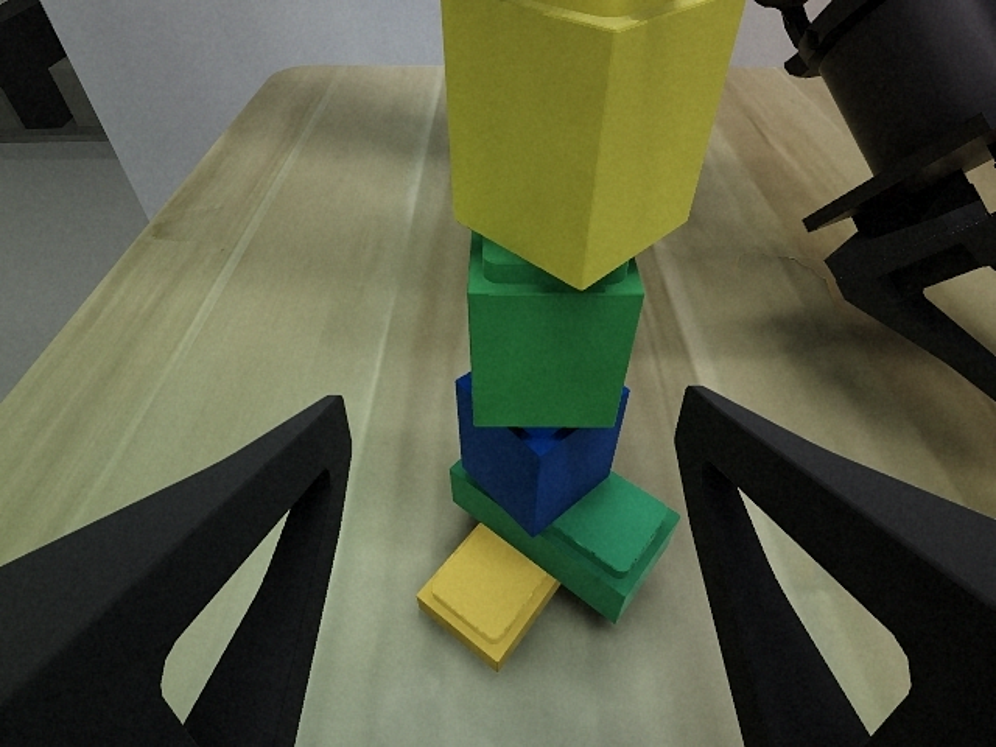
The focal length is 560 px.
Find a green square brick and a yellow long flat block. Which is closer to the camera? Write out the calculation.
Green square brick: at (581, 358), depth ≈ 11.2 cm
Yellow long flat block: at (484, 595), depth ≈ 16.8 cm
Comparison: 11.2 < 16.8
Closer: green square brick
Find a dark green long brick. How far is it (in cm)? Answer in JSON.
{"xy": [612, 547], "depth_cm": 15.4}
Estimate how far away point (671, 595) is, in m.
0.183
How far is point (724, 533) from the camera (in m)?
0.093
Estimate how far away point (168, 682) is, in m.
0.165
